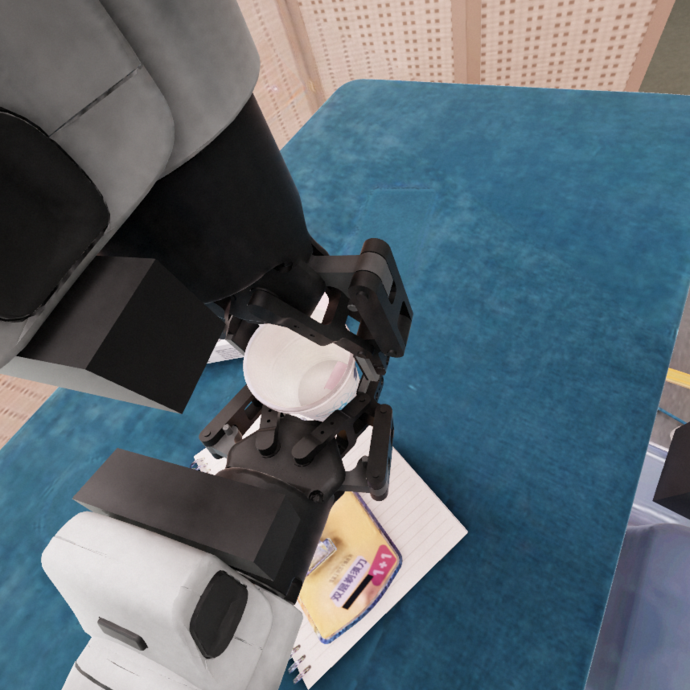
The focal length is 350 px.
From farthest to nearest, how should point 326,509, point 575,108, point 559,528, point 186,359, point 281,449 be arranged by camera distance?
1. point 575,108
2. point 559,528
3. point 281,449
4. point 326,509
5. point 186,359

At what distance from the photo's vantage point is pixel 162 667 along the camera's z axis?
137 millimetres

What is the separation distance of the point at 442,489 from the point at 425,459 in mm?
33

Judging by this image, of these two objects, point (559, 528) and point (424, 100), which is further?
point (424, 100)

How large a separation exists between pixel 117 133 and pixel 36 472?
567mm

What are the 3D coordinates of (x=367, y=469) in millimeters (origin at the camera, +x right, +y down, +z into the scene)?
(16, 77, 214)

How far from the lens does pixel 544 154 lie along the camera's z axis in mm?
530

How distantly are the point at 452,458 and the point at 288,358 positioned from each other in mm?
199

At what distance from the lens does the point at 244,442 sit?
24.7 cm

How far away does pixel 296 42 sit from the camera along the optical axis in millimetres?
1058

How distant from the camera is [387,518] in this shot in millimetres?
330

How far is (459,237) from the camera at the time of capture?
0.49 m

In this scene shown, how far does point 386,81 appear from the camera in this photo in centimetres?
75.4

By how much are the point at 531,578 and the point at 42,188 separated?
0.38m

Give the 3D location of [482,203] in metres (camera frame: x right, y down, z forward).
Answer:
(0.209, -0.205, 0.512)

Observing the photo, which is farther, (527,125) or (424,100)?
(424,100)

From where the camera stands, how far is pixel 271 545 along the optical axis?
0.449ft
